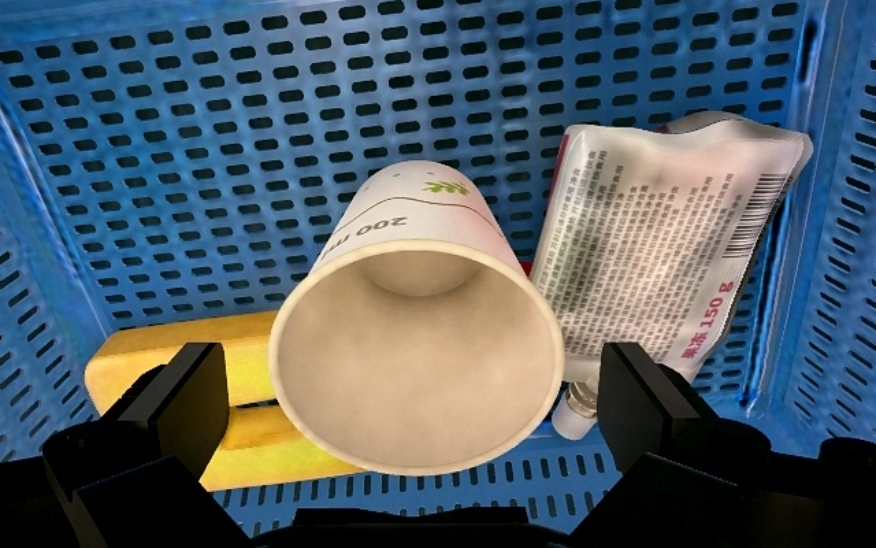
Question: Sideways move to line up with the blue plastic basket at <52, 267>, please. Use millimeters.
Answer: left by 129

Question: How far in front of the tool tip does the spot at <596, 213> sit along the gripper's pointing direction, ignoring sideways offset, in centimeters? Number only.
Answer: 4.7

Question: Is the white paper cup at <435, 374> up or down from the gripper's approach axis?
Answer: down

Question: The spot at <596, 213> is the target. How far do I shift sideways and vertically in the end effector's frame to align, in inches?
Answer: right by 2.1; up by 1.1

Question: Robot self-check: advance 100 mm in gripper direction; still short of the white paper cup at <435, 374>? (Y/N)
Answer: N

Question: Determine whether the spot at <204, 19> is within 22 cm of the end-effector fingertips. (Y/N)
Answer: Y

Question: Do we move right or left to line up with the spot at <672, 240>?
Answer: right

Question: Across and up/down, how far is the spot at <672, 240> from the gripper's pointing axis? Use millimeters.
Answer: right by 80; up by 18

